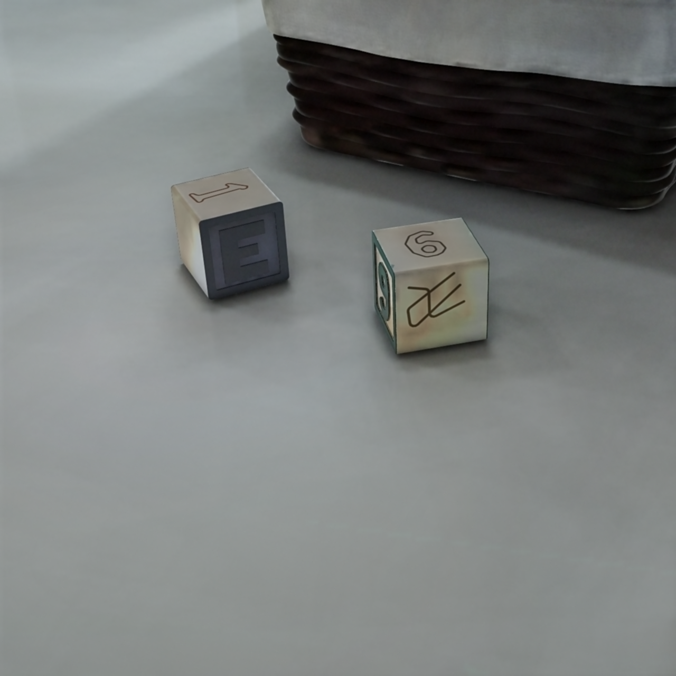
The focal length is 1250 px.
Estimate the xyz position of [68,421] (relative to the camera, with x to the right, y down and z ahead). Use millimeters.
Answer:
(-80, 25, 372)

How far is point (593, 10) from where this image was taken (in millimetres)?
409

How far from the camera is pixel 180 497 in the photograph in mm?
341

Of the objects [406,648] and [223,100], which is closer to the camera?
[406,648]

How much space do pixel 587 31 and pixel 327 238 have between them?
0.116m

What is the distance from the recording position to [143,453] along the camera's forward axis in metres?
0.358

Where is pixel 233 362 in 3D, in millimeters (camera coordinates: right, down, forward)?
(-33, 8, 394)

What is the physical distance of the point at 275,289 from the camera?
1.410ft

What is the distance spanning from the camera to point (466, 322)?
1.282 ft

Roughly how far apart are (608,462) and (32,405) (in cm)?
17.1

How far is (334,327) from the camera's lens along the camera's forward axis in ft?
1.339

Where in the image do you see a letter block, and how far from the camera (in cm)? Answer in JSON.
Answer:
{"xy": [232, 258], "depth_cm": 42.0}

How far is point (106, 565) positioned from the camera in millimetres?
320

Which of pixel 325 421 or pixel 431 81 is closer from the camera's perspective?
pixel 325 421

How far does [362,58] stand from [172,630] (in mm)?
257

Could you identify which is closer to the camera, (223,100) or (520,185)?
(520,185)

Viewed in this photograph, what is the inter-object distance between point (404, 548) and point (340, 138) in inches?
9.25

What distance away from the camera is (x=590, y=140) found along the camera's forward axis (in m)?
0.454
